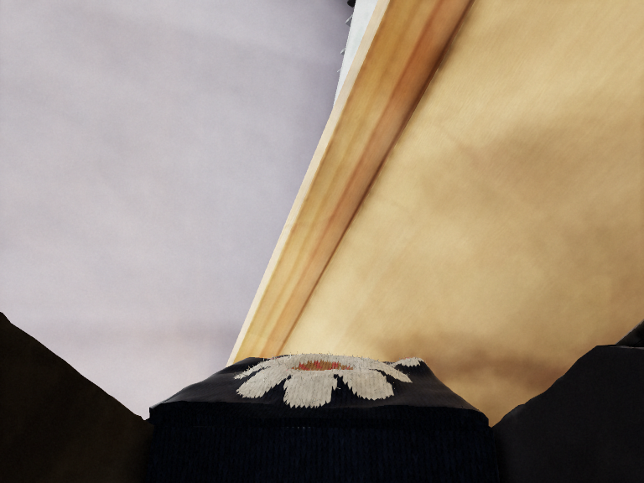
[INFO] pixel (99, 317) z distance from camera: 28.9 cm
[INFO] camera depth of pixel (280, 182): 35.6 cm
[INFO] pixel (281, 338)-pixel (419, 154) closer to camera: pixel (419, 154)
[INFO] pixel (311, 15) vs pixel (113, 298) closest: pixel (113, 298)
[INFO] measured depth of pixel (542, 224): 11.1 cm
